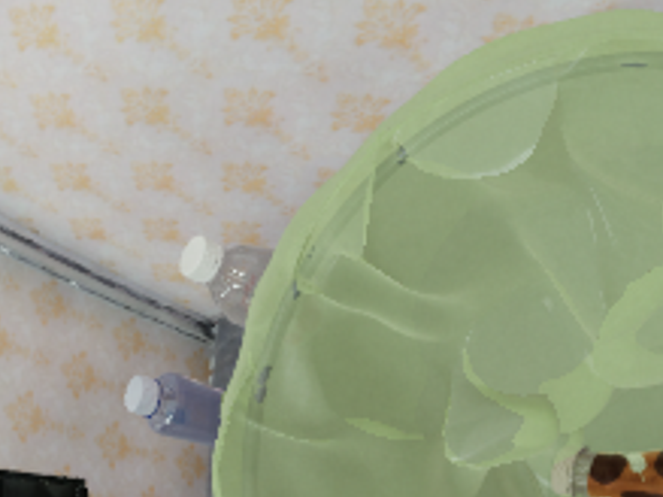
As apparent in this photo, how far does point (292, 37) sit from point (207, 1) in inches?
2.76

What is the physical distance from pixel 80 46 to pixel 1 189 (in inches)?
9.63

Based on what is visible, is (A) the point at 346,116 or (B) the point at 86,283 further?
(B) the point at 86,283

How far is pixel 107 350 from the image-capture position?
0.705 metres

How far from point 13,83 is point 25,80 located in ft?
0.048

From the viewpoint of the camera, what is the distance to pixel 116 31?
1.348 ft

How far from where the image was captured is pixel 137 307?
73.1 centimetres

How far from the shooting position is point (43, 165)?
546 millimetres

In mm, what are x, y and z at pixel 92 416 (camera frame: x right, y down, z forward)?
(-305, 195, 653)

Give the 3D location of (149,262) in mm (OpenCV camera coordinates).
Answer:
(-228, 13, 697)

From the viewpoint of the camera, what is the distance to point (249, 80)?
0.451m

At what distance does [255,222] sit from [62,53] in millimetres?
275

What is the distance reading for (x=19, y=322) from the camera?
0.620 m

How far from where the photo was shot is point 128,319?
747 mm

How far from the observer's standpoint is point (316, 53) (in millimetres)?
424
